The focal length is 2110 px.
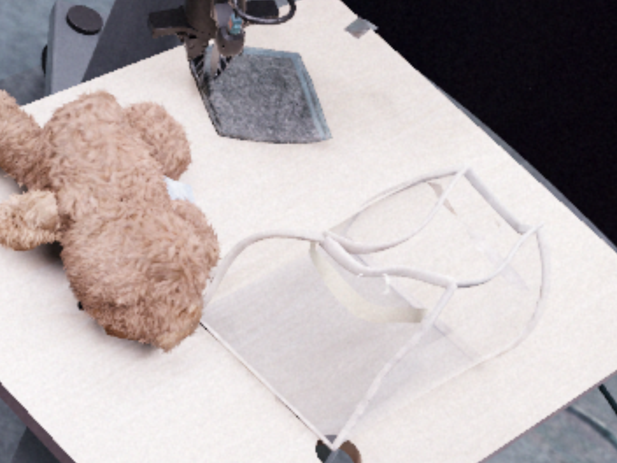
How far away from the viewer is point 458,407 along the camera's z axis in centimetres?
216.0

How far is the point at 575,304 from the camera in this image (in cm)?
235.2

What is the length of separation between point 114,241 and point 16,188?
0.212 m

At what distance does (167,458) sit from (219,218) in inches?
13.86

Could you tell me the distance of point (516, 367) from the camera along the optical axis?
2239mm

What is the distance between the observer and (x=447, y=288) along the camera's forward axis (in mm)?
1989

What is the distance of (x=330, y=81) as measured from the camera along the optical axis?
2.468 metres

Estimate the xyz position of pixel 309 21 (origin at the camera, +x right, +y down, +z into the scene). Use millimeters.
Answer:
(1, -250, 2536)

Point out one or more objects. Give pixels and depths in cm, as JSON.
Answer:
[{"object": "clear bag", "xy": [344, 297], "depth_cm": 202.6}, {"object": "brown teddy bear", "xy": [70, 162], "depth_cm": 203.8}]

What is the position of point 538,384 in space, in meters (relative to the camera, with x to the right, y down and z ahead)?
(0.243, 0.162, 2.233)

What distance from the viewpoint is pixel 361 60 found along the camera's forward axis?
2.522 metres

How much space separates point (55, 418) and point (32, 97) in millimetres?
1338

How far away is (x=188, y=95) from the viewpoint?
2.348 meters

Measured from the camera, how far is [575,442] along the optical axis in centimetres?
313.2

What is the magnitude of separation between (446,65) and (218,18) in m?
1.430

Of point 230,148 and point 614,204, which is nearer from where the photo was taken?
point 230,148
